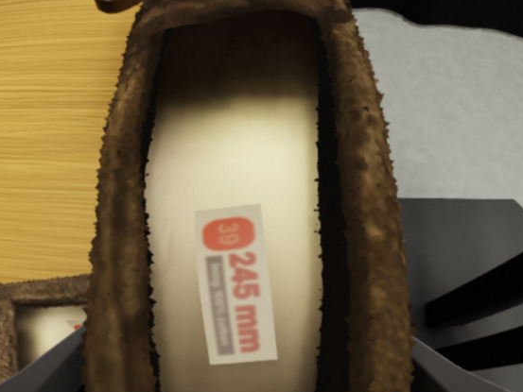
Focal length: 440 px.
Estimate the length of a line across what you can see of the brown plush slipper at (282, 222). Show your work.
Actual size ≈ 6.7 cm
Edges: (95, 222), (402, 222)
Size in pixels = 402 - 95 = 307 px
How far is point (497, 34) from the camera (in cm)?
147.3
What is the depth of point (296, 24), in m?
0.172
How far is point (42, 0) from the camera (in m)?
0.424
